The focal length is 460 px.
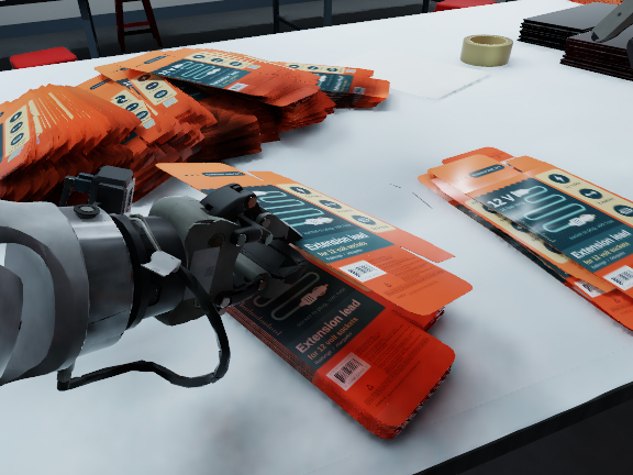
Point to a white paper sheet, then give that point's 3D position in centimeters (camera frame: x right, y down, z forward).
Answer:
[412, 76], at (20.2, -35.3, 99.4)

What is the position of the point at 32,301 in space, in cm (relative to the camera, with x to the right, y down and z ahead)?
(-13.6, 3.0, 20.9)

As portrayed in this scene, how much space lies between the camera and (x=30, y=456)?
0.335 m

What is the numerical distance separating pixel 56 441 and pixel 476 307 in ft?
1.245

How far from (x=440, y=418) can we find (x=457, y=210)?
28.9cm

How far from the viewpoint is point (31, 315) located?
0.690 ft

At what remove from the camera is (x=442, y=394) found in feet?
1.304

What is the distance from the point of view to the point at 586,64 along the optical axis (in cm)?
102.6

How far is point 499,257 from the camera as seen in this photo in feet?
1.742

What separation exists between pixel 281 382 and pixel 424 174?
0.384m

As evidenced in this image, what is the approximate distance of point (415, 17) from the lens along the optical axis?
4.768 feet

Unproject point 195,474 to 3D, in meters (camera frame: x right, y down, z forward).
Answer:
(-0.088, 0.164, 0.336)

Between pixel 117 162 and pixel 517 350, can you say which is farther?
pixel 117 162

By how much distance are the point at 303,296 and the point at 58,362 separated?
0.904ft

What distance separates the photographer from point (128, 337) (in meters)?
0.423

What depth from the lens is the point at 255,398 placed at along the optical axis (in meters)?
0.384

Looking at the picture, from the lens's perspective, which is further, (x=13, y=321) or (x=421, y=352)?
(x=421, y=352)

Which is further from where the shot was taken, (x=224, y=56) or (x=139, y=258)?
(x=224, y=56)

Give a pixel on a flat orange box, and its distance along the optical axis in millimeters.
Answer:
[373,238], 411 millimeters
